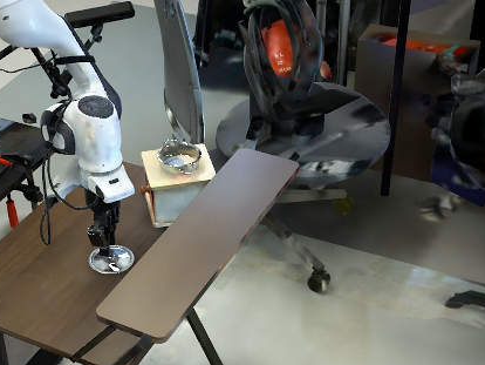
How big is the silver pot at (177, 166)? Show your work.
Physical size ≈ 10.0 cm
Edge pixels: (157, 153), (199, 163)
Size in pixels = √((199 - 157)² + (163 - 153)²) = 43 px
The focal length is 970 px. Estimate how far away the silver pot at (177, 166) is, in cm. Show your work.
Depth = focal length · physical size / size in pixels = 970 · 10.0 / 43 = 225.6 cm
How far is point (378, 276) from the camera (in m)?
3.098
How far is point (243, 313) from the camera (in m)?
2.993
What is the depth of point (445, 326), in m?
2.894
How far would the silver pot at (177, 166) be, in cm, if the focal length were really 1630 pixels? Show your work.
Depth = focal length · physical size / size in pixels = 1630 · 10.0 / 43 = 379.1 cm
